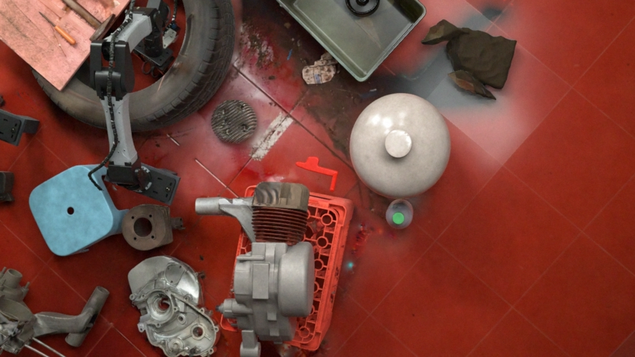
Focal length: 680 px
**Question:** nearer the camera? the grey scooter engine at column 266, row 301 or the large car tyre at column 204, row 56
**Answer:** grey scooter engine

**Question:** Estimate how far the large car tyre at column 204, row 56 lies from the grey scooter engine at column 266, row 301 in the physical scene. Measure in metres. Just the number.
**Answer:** 0.73

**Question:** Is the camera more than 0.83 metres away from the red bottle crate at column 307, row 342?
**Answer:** Yes

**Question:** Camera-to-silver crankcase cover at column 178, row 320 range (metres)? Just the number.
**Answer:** 2.14

